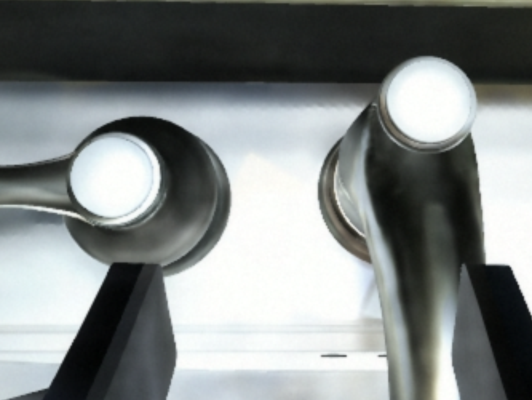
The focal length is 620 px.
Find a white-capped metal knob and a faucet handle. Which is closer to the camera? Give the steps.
White-capped metal knob: pixel (414, 90), depth: about 16.3 cm
Faucet handle: pixel (95, 176), depth: about 20.0 cm
Comparison: 16.3 < 20.0
Closer: white-capped metal knob
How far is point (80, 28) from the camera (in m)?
0.219
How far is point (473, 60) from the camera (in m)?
0.243
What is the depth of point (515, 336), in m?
0.082
